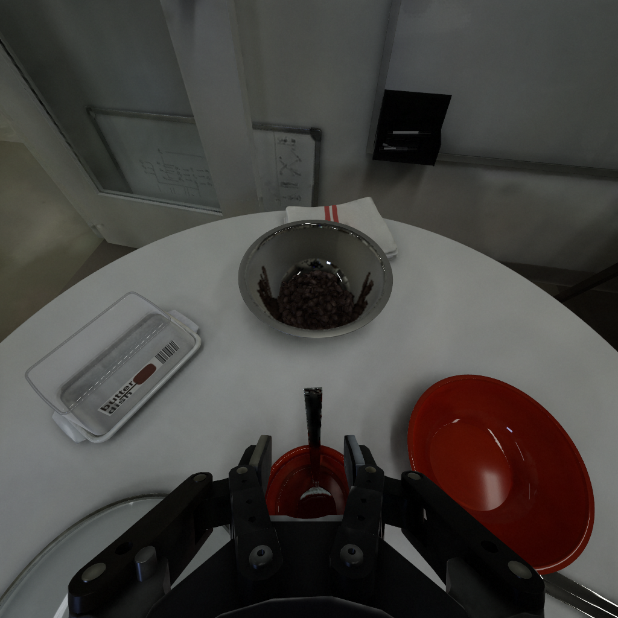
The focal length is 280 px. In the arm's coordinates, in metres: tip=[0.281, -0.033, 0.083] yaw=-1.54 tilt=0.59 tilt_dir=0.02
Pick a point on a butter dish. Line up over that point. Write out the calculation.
Butter dish: pixel (100, 360)
Where the gripper would land: (307, 468)
Offset right in the image ≈ -0.214 m
Offset up in the image ≈ 0.093 m
Image right, in the arm's axes = (cos(yaw), sin(yaw)) = (cos(-1.54), sin(-1.54)) = (0.031, -1.000)
Image up, in the arm's axes = (-sin(yaw), cos(yaw)) = (1.000, 0.031)
Move = offset right × image right + offset up × image up = -0.214 × (0.031, -1.000) + 0.093 × (1.000, 0.031) = (0.086, 0.217) m
New position = tip + move = (0.281, -0.033) + (0.086, 0.217) = (0.367, 0.184) m
Distance to move = √(0.086² + 0.217²) = 0.233 m
Lined up before moving (within 0.02 m)? 0.233 ≥ 0.02, so no
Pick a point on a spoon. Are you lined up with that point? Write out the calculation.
Spoon: pixel (309, 504)
Where the gripper would land: (307, 468)
Offset right in the image ≈ 0.002 m
Offset up in the image ≈ -0.032 m
Image right, in the arm's axes = (cos(yaw), sin(yaw)) = (cos(-1.54), sin(-1.54)) = (0.031, -1.000)
Image up, in the arm's axes = (-sin(yaw), cos(yaw)) = (1.000, 0.031)
Move = offset right × image right + offset up × image up = 0.002 × (0.031, -1.000) + (-0.032) × (1.000, 0.031) = (-0.032, -0.003) m
New position = tip + move = (0.281, -0.033) + (-0.032, -0.003) = (0.249, -0.036) m
Distance to move = √((-0.032)² + (-0.003)²) = 0.032 m
Lined up (within 0.02 m)? 0.032 ≥ 0.02, so no
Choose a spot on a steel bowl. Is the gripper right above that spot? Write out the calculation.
Steel bowl: pixel (314, 242)
Where the gripper would land: (307, 468)
Offset right in the image ≈ 0.011 m
Offset up in the image ≈ 0.302 m
Image right, in the arm's axes = (cos(yaw), sin(yaw)) = (cos(-1.54), sin(-1.54)) = (0.031, -1.000)
Image up, in the arm's axes = (-sin(yaw), cos(yaw)) = (1.000, 0.031)
Move = offset right × image right + offset up × image up = 0.011 × (0.031, -1.000) + 0.302 × (1.000, 0.031) = (0.302, -0.002) m
New position = tip + move = (0.281, -0.033) + (0.302, -0.002) = (0.583, -0.035) m
Distance to move = √(0.302² + (-0.002)²) = 0.302 m
Lined up (within 0.02 m)? 0.302 ≥ 0.02, so no
